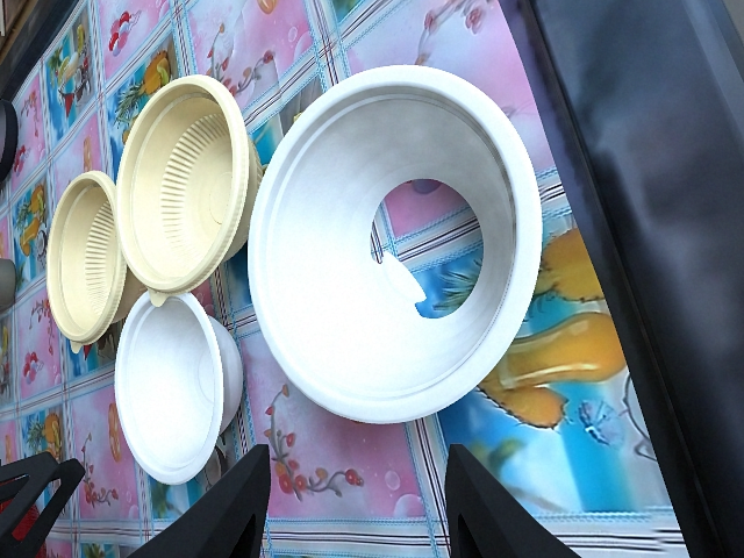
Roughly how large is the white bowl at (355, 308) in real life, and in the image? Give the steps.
Actual size ~ 15.0 cm
Edges: (394, 65), (394, 422)
Size in pixels = 422 - 65 = 357 px
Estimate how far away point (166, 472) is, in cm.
29.9
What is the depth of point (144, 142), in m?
0.342
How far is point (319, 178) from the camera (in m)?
0.243
